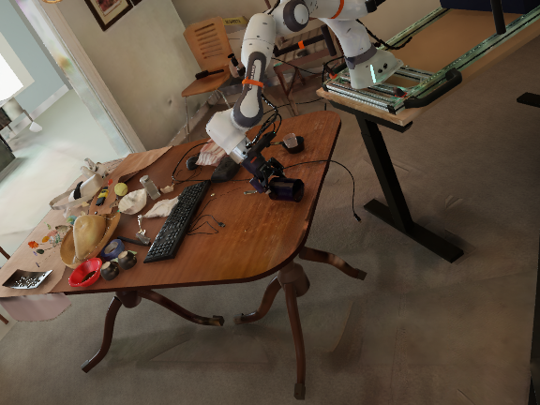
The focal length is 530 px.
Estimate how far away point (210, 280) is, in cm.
170.6
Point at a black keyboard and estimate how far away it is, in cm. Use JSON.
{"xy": [188, 204], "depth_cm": 211.2}
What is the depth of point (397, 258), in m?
2.53
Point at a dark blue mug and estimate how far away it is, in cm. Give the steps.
Position in the image: (290, 192)
Opposite edges: (272, 188), (303, 191)
Span in pixels = √((303 - 272)² + (191 - 188)²) = 31 px
Real span ≈ 10.9 cm
Distance from the camera = focal length × real span / span in pixels = 530 × 10.9 / 31 = 186.4 cm
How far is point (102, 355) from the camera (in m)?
2.88
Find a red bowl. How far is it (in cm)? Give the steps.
Position in the image: (82, 272)
Opposite edges: (73, 286), (100, 259)
Span in pixels = √((100 - 73)² + (286 - 259)²) = 38 px
Real span ≈ 14.3 cm
Distance from the camera = focal length × real span / span in pixels = 530 × 14.3 / 38 = 199.4 cm
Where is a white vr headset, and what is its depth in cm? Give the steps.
Position in the image: (77, 197)
Opposite edges: (58, 209), (102, 177)
Span in pixels = √((102 - 58)² + (209 - 177)²) = 54 px
Real span ≈ 26.2 cm
Distance from the camera = focal length × real span / span in pixels = 530 × 26.2 / 54 = 257.1 cm
